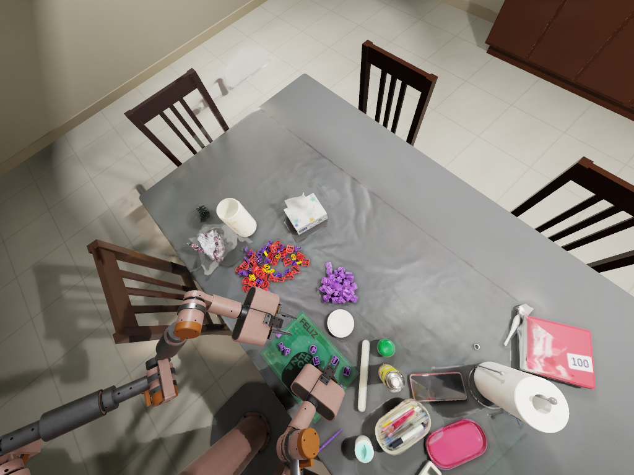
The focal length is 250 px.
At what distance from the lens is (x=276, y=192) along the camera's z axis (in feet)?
3.936

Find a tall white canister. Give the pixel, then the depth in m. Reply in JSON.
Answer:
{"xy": [231, 214], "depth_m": 1.090}

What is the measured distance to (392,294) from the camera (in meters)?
0.972

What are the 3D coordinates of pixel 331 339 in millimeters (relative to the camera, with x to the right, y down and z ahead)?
(55, 385, 939)

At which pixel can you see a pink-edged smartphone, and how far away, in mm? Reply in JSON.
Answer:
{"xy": [444, 380], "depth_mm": 843}

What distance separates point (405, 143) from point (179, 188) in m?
1.147

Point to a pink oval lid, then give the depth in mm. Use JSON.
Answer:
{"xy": [472, 441], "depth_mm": 784}

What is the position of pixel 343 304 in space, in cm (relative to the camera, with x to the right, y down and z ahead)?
(10.5, 26.3, 98.0)

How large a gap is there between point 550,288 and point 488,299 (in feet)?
0.737

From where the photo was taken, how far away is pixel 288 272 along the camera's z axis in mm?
1052

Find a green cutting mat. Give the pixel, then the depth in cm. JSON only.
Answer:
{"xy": [321, 343], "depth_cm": 93.6}

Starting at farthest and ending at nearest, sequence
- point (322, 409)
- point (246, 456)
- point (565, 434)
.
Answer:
point (246, 456)
point (565, 434)
point (322, 409)

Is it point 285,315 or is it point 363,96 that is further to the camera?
point 363,96

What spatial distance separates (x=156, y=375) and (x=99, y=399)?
5.16 inches

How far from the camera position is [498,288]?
93.6 centimetres

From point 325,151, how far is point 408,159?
0.403m

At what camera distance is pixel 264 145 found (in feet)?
4.309

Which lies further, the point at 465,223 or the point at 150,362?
the point at 465,223

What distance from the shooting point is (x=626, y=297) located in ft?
2.876

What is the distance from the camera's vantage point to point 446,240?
3.355 ft

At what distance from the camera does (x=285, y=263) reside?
107.0 centimetres
